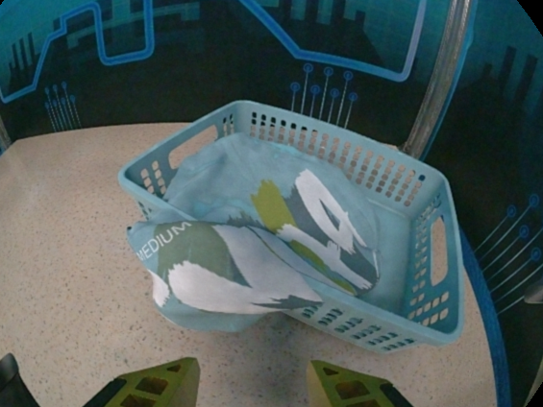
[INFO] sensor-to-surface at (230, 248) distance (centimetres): 10.6
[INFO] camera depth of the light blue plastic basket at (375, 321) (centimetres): 10.7
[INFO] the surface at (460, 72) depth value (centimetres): 27.0
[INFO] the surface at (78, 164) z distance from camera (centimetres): 30.1
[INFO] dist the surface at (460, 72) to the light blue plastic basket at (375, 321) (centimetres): 45.6
